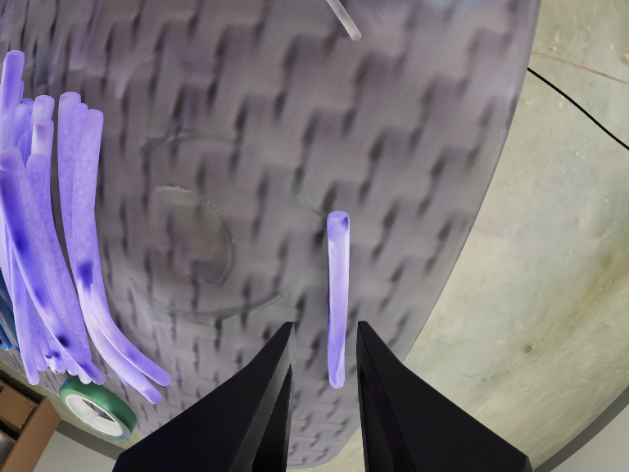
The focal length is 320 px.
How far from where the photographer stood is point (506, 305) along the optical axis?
0.997 meters

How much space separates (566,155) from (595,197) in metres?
0.238

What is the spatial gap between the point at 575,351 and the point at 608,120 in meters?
1.117

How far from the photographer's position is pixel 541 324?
3.412 feet

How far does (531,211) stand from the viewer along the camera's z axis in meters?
0.836

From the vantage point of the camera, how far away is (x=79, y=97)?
0.077 m

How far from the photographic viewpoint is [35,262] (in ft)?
0.251

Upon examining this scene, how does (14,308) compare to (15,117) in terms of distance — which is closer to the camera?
(15,117)

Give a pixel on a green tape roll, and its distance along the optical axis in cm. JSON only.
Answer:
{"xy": [72, 401], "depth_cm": 15.6}

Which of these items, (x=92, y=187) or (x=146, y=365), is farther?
(x=146, y=365)

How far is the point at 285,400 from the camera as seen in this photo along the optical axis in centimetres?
8.9

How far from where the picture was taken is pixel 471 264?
3.036 feet

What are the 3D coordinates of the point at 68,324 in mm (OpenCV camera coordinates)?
(-111, 40, 108)

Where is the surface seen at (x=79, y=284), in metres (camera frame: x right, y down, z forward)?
(-0.091, 0.019, 0.098)

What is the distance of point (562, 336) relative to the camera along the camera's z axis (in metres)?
1.075

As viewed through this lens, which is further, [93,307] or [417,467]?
[93,307]

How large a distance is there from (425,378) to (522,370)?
20.23 inches

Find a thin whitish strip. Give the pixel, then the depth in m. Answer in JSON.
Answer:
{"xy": [355, 34], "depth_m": 0.071}

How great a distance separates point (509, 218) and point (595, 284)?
2.115ft
